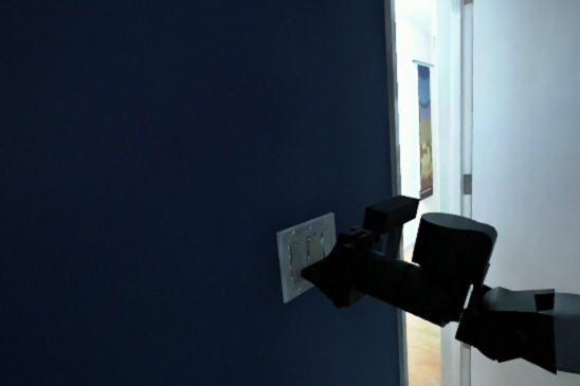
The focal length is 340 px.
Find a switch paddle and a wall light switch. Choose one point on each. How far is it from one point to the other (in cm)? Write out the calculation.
Switch paddle: pixel (296, 274), depth ~ 53.2 cm
Wall light switch: pixel (311, 230), depth ~ 56.3 cm
Offset across the image ~ 7.6 cm
Depth offset = 56.3 - 53.2 = 3.1 cm
Straight-line distance = sqrt(offset across the image**2 + depth offset**2) = sqrt(7.6**2 + 3.1**2) = 8.2 cm
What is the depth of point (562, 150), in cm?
119.2
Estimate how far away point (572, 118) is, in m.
1.157
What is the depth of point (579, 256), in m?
1.226
